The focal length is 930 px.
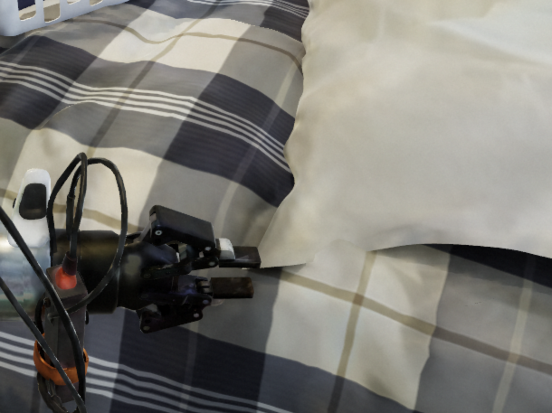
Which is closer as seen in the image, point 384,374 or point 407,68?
point 384,374

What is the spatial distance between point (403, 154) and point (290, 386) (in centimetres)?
24.7

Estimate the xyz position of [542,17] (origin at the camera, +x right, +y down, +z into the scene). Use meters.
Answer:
(0.275, -0.195, 0.999)

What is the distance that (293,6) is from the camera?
4.069ft

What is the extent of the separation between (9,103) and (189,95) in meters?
0.192

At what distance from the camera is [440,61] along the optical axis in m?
0.963

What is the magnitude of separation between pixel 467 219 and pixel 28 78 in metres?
0.497

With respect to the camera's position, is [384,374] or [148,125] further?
[148,125]

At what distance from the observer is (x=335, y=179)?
90.0 cm

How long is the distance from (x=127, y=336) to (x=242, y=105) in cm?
28.3

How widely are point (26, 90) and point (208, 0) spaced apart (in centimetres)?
34.7

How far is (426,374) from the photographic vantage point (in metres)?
0.851

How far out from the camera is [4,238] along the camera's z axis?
752mm

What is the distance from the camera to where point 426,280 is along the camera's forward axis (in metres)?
0.861

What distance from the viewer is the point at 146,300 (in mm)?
821

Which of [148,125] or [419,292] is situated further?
[148,125]

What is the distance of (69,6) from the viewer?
114.1 cm

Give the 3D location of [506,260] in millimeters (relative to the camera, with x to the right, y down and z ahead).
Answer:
(212, 51, 879)

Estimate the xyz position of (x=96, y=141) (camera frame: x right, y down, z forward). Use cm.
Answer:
(-18.6, -6.8, 96.2)

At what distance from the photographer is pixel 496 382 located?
83.4 cm

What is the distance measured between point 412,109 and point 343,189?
109mm
